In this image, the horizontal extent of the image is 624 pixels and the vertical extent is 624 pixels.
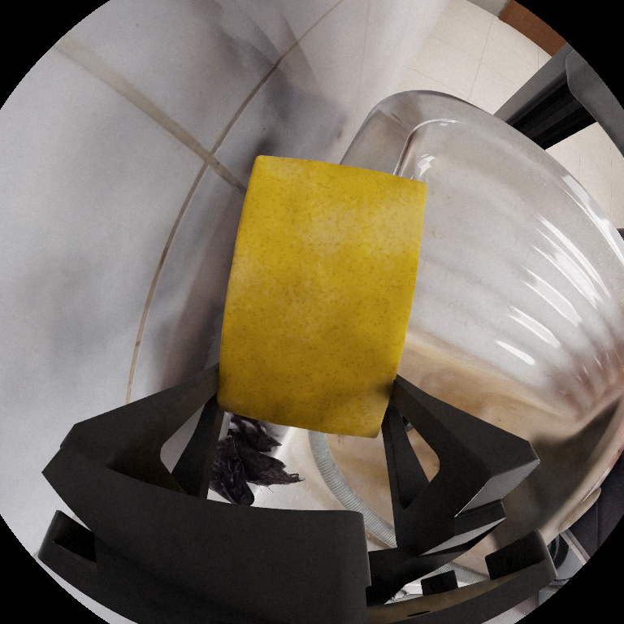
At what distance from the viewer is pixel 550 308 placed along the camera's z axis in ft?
0.577

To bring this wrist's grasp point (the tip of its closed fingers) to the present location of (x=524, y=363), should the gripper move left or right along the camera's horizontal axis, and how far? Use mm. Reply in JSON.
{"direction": "right", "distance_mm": 238}

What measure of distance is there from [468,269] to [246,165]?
231 mm

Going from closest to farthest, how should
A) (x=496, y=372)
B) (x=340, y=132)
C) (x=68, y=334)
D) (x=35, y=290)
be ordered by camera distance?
(x=35, y=290) < (x=68, y=334) < (x=496, y=372) < (x=340, y=132)

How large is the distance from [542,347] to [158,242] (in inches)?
14.83

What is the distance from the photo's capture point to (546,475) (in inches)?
9.07

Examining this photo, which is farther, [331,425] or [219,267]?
[219,267]

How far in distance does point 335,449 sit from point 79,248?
45.3cm

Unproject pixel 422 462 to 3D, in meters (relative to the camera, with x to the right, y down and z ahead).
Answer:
(0.234, 0.317, 0.440)

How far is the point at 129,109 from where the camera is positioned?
0.076 metres

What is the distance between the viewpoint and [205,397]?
0.087 metres

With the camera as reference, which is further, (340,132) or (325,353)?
(340,132)

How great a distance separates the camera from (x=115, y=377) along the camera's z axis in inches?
6.73

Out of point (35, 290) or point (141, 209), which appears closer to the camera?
point (35, 290)

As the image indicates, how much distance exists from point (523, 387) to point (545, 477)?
213 mm

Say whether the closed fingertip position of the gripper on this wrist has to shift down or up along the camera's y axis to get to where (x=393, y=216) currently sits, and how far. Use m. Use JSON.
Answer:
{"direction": "up", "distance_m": 0.066}

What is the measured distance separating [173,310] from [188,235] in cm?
8.1

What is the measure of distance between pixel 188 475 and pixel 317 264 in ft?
0.318

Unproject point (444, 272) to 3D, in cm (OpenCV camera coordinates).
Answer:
(11.3, -3.4, 19.7)

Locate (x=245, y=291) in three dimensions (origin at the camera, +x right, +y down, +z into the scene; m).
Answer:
(-0.025, -0.008, 0.095)

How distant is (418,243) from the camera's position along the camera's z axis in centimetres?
9.0

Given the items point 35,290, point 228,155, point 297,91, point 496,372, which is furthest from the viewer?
point 496,372

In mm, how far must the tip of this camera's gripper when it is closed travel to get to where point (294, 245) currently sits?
59

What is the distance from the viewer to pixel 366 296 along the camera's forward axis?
0.306ft

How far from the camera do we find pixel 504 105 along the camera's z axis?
0.311 m

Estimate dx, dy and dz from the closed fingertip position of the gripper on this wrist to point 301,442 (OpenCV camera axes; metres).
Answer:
(-0.014, 0.185, 0.270)

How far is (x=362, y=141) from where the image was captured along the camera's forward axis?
0.122 meters
